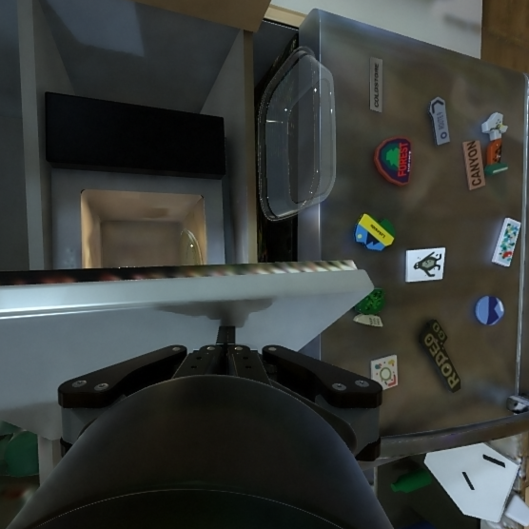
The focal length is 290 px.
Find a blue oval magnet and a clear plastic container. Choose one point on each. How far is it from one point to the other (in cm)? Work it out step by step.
Blue oval magnet: pixel (494, 313), depth ~ 55.3 cm
Clear plastic container: pixel (299, 152), depth ~ 46.3 cm
Difference across the image ~ 48.1 cm
Depth difference = 55.3 - 46.3 = 9.0 cm
Distance = sqrt(difference across the image**2 + depth difference**2) = sqrt(48.1**2 + 9.0**2) = 48.9 cm
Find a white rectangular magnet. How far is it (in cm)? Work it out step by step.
Location: (427, 264)
Edges: (424, 249), (426, 280)
Apparent span = sqrt((426 - 424)**2 + (280 - 249)**2) = 31 px
True span ~ 5.4 cm
Distance = focal length * true span / apparent span = 290 * 5.4 / 31 = 50.5 cm
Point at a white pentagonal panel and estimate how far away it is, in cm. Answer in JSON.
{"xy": [474, 478], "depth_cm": 90.4}
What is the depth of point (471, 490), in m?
0.913
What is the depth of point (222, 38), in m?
0.517
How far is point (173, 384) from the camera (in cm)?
6.1
